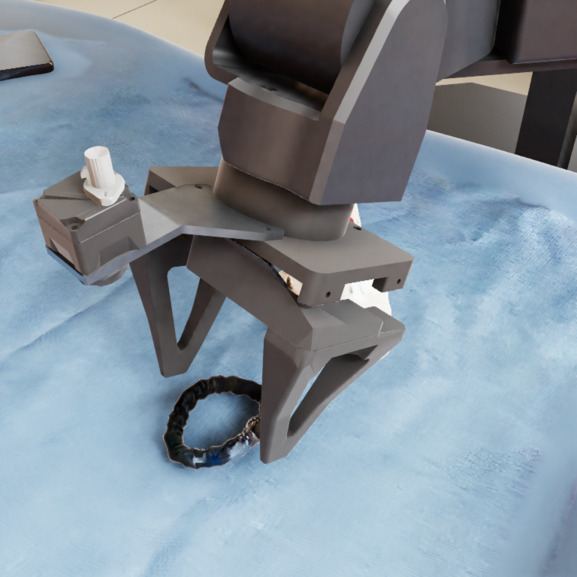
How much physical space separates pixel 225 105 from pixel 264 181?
0.031 meters

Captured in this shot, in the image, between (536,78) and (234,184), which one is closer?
(234,184)

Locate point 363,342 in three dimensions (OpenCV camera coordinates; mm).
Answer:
(29, 21, 295)

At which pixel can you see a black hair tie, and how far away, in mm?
(177, 431), 362 mm

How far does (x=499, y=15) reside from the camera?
32.2 centimetres

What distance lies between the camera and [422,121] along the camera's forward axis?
28.9cm

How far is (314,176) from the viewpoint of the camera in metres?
0.264

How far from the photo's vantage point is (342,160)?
0.870 feet

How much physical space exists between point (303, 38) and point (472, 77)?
1732mm

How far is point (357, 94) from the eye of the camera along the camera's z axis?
0.255 meters

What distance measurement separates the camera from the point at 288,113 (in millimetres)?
265

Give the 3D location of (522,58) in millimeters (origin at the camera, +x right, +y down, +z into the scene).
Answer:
(95, -94, 312)

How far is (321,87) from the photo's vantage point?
0.276 meters

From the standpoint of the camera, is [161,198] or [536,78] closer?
[161,198]

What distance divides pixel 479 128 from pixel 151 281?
875 millimetres

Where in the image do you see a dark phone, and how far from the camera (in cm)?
(18,63), 64.6 cm

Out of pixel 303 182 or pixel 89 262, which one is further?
pixel 303 182

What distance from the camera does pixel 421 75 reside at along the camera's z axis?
275 millimetres

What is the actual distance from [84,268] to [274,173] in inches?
3.00
